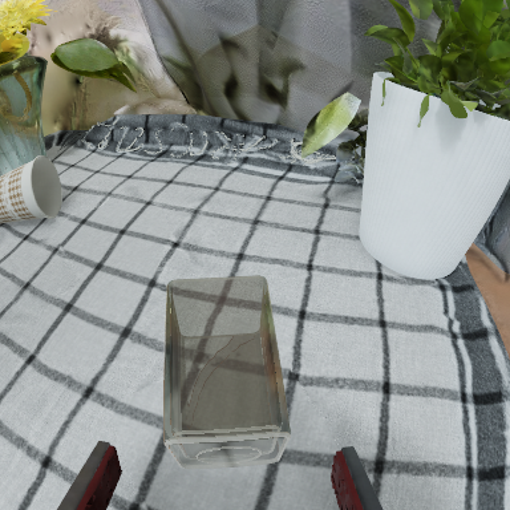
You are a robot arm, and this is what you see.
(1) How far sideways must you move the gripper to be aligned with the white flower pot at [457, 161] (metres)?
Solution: The side offset from the fingertips to the white flower pot works out to 0.154 meters right.
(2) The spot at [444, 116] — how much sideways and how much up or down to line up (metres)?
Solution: To aim the arm at the spot at [444, 116], jog it 0.139 meters right and 0.162 meters up.
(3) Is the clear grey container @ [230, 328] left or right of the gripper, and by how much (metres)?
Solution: The lateral shift required before the jaws line up with the clear grey container @ [230, 328] is 0.001 meters right.
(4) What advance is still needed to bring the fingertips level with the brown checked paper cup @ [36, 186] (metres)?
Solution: The forward distance from the fingertips along the approach axis to the brown checked paper cup @ [36, 186] is 0.266 meters.
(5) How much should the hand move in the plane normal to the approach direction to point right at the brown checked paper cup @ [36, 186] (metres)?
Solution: To center the brown checked paper cup @ [36, 186] on the tool axis, the gripper moves 0.254 meters left and 0.129 meters up.
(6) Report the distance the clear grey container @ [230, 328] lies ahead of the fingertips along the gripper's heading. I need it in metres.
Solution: Measured along the approach axis, the fingertips are short of the clear grey container @ [230, 328] by 0.055 meters.
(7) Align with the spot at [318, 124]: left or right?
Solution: With the gripper as reference, the spot at [318, 124] sits to the right.
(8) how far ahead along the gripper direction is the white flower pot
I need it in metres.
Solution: The approach depth from the fingertips to the white flower pot is about 0.099 meters.
